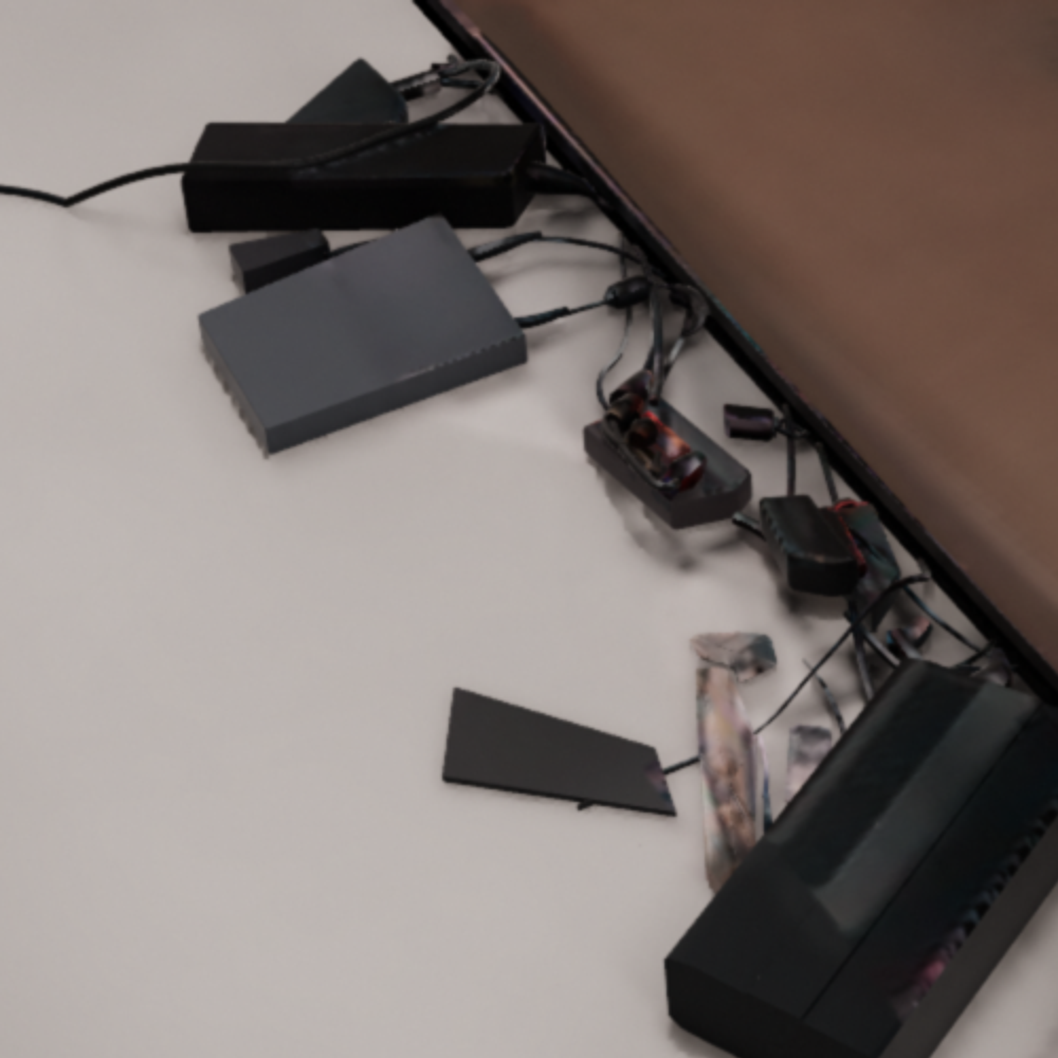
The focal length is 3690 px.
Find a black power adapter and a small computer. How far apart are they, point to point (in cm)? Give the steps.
Black power adapter: pixel (436, 176), depth: about 230.6 cm
Small computer: pixel (362, 360), depth: about 220.3 cm
Difference across the image: about 13.4 cm
Depth difference = 230.6 - 220.3 = 10.3 cm
Straight-line distance = sqrt(difference across the image^2 + depth difference^2) = sqrt(13.4^2 + 10.3^2) = 16.9 cm
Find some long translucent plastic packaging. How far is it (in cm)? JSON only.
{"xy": [722, 811], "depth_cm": 191.2}
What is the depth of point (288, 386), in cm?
219.0
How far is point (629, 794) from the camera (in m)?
1.927
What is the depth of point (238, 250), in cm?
230.0
